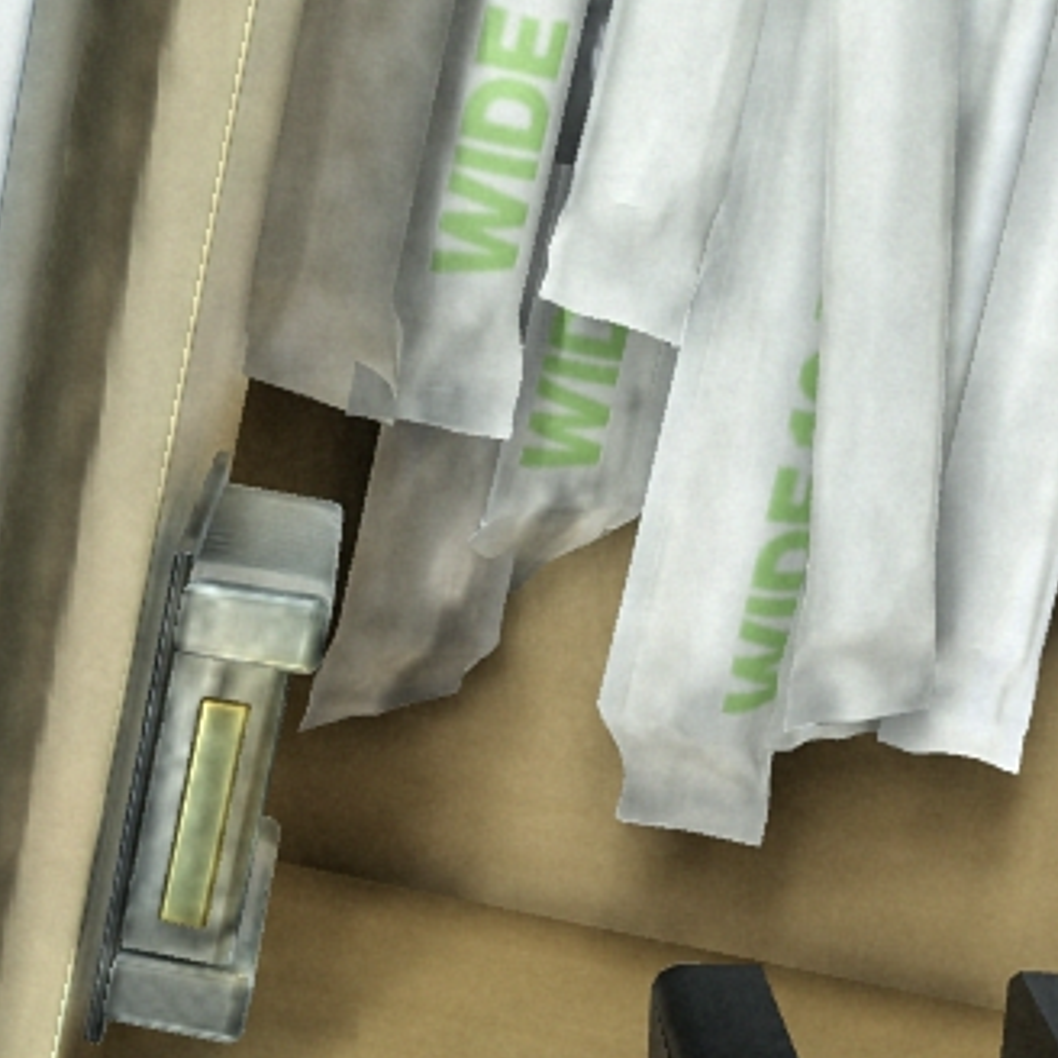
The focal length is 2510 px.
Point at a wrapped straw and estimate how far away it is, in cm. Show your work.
Position in the image: (862, 524)
Endpoints: (823, 297), (948, 304)
Apparent size = sqrt((948 - 823)^2 + (304 - 297)^2) = 125 px
Physical size: about 1.1 cm
Distance from the camera = focal length * physical size / apparent size = 2510 * 1.1 / 125 = 22.1 cm
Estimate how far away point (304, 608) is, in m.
0.197
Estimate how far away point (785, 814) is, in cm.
28.4
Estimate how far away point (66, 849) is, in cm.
19.6
